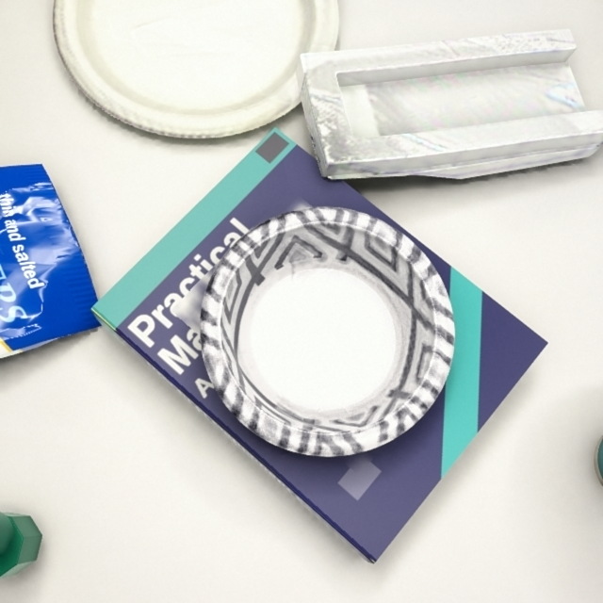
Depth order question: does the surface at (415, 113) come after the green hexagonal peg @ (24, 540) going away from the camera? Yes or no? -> yes
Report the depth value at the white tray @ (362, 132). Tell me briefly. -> 50.8 cm from the camera.
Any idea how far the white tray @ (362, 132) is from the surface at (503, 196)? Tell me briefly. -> Around 12.5 cm.
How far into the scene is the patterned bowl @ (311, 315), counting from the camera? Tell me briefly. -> Estimated at 46.2 cm.
